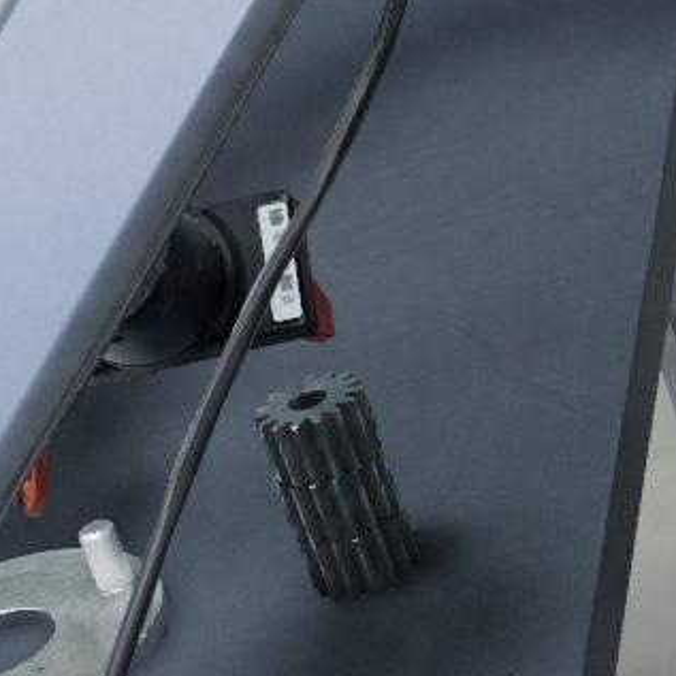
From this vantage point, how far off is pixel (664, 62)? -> 6 feet
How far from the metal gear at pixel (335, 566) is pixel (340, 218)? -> 1 foot
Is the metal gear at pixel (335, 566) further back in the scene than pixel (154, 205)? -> yes
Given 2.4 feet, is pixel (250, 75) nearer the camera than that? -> no
